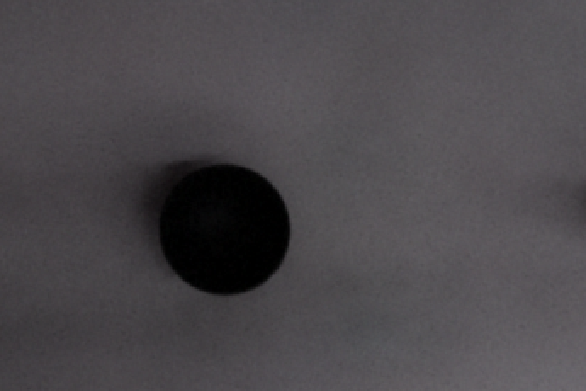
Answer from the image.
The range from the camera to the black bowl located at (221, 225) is 58 cm.
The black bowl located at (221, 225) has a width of 12 cm.
